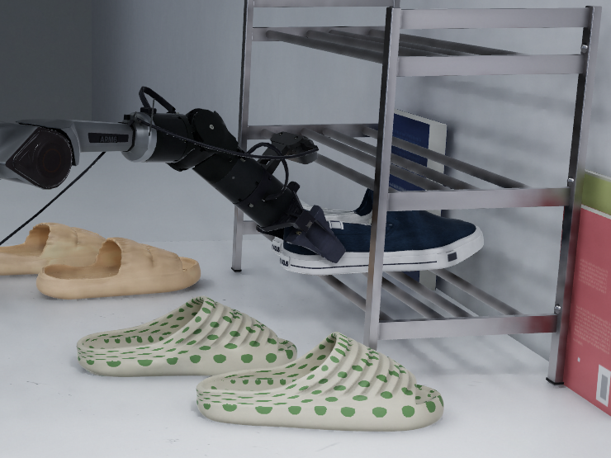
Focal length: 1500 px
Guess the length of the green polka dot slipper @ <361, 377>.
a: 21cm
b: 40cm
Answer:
a
